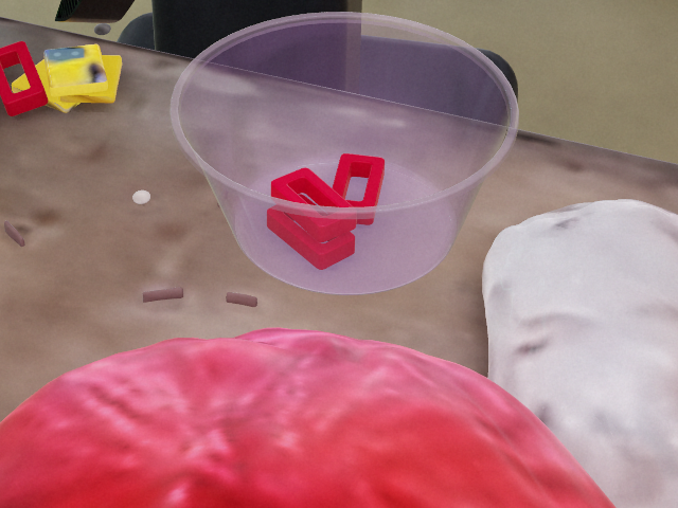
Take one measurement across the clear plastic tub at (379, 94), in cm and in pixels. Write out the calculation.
Actual size ≈ 16.0 cm
Edges: (198, 56), (466, 218)
Apparent size = √((466 − 198)² + (218 − 56)²) = 313 px
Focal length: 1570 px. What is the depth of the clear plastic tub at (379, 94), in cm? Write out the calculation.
Depth = focal length × actual size / apparent size = 1570 × 16.0 / 313 = 80.3 cm
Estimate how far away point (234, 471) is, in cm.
48.3
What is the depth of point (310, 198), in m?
0.81
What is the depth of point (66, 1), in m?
0.77
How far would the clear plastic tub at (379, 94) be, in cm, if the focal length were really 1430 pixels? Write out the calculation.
Depth = focal length × actual size / apparent size = 1430 × 16.0 / 313 = 73.1 cm
